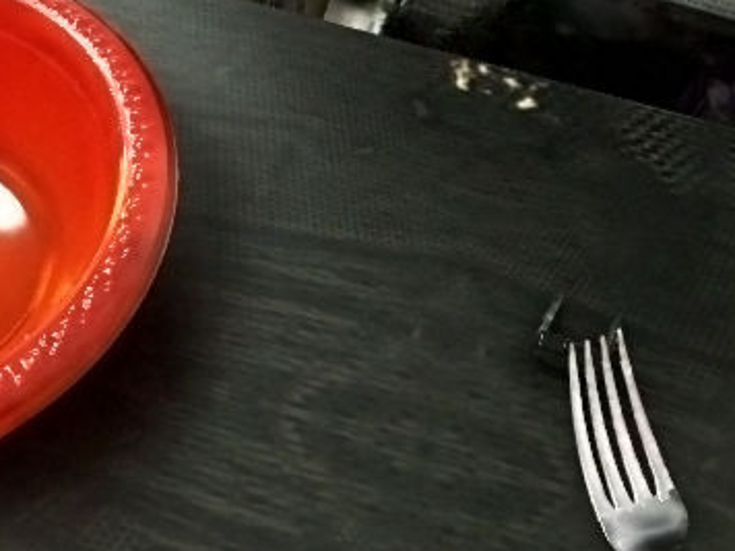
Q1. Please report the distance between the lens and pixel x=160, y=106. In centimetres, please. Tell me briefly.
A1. Relative to the camera, pixel x=160, y=106 sits at a depth of 26.4 cm.

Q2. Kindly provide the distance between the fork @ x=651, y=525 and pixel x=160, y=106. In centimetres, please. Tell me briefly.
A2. Pixel x=160, y=106 lies at a distance from the fork @ x=651, y=525 of about 19.0 cm.

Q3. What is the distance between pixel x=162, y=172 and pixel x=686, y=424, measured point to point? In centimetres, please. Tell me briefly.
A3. The vector from pixel x=162, y=172 to pixel x=686, y=424 has a length of 18.1 cm.

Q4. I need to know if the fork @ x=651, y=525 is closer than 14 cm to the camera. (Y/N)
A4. N

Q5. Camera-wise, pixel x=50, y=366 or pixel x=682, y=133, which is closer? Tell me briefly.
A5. Measured from the camera, the closer of pixel x=50, y=366 and pixel x=682, y=133 is pixel x=50, y=366.

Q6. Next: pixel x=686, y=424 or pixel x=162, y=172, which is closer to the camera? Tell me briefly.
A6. Checking pixel x=686, y=424 against pixel x=162, y=172, the one with less depth is pixel x=162, y=172.

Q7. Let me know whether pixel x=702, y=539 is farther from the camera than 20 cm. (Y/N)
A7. Y

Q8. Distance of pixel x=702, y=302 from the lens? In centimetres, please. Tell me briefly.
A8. Pixel x=702, y=302 is at a depth of 31.6 cm.

